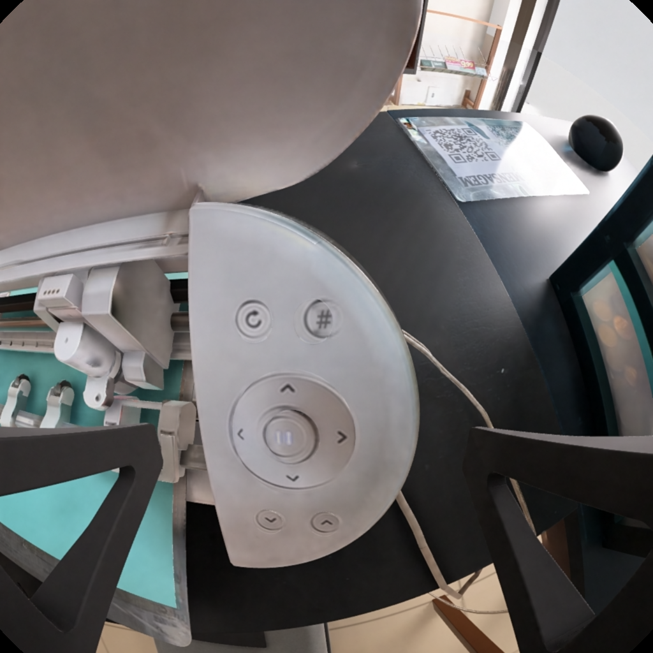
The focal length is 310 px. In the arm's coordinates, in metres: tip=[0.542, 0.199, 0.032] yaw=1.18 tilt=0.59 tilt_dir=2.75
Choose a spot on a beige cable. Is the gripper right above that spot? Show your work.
Beige cable: at (458, 594)
Where the gripper would land: (310, 456)
Offset right in the image ≈ 0.089 m
Offset up in the image ≈ -0.103 m
Image right, in the arm's axes = (cos(yaw), sin(yaw)) = (cos(1.18), sin(1.18)) = (0.381, 0.925)
Image up, in the arm's axes = (-sin(yaw), cos(yaw)) = (-0.925, 0.381)
Move = offset right × image right + offset up × image up = 0.089 × (0.381, 0.925) + (-0.103) × (-0.925, 0.381) = (0.129, 0.043) m
New position = tip + move = (0.542, 0.199) + (0.129, 0.043) = (0.671, 0.242) m
Distance to move = √(0.129² + 0.043²) = 0.136 m
Lined up (within 0.02 m)? 0.136 ≥ 0.02, so no
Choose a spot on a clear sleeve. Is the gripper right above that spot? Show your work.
Clear sleeve: at (474, 163)
Where the gripper would land: (310, 456)
Offset right in the image ≈ 0.160 m
Offset up in the image ≈ 0.263 m
Image right, in the arm's axes = (cos(yaw), sin(yaw)) = (cos(1.18), sin(1.18)) = (0.381, 0.925)
Image up, in the arm's axes = (-sin(yaw), cos(yaw)) = (-0.925, 0.381)
Move = offset right × image right + offset up × image up = 0.160 × (0.381, 0.925) + 0.263 × (-0.925, 0.381) = (-0.182, 0.248) m
New position = tip + move = (0.542, 0.199) + (-0.182, 0.248) = (0.360, 0.447) m
Distance to move = √((-0.182)² + 0.248²) = 0.308 m
Lined up (within 0.02 m)? 0.308 ≥ 0.02, so no
